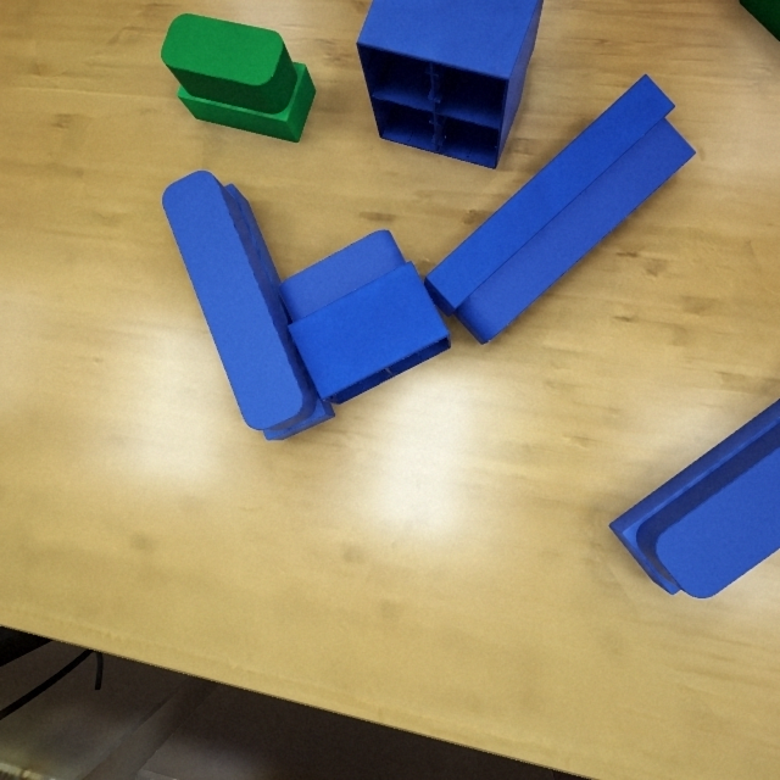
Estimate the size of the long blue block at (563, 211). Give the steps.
Physical size ≈ 12.2 cm
Opposite edges: (452, 314), (665, 118)
Size in the image = √((665 − 452)² + (314 − 118)²) = 289 px
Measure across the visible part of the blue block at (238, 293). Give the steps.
Physical size ≈ 12.8 cm
Opposite edges: (190, 174), (296, 433)
Size in the image = √((296 − 190)² + (433 − 174)²) = 280 px
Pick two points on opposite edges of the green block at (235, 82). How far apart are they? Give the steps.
Physical size ≈ 5.1 cm
Opposite edges: (225, 125), (249, 25)
Size in the image = √((249 − 225)² + (125 − 25)²) = 103 px
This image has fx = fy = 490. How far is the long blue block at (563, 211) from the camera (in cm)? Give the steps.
Depth = focal length × physical size ÷ size in the image = 490 × 12.2 ÷ 289 = 20.7 cm
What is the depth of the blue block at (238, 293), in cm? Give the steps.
Depth = focal length × physical size ÷ size in the image = 490 × 12.8 ÷ 280 = 22.4 cm
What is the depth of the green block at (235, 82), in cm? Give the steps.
Depth = focal length × physical size ÷ size in the image = 490 × 5.1 ÷ 103 = 24.3 cm
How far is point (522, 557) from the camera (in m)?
0.227
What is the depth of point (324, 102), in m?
0.263
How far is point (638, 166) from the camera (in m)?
0.209
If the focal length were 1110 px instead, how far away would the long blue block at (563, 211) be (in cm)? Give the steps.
Depth = focal length × physical size ÷ size in the image = 1110 × 12.2 ÷ 289 = 46.9 cm
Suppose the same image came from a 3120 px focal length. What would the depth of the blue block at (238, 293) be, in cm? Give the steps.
Depth = focal length × physical size ÷ size in the image = 3120 × 12.8 ÷ 280 = 142.6 cm
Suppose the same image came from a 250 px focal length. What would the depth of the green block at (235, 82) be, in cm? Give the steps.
Depth = focal length × physical size ÷ size in the image = 250 × 5.1 ÷ 103 = 12.4 cm
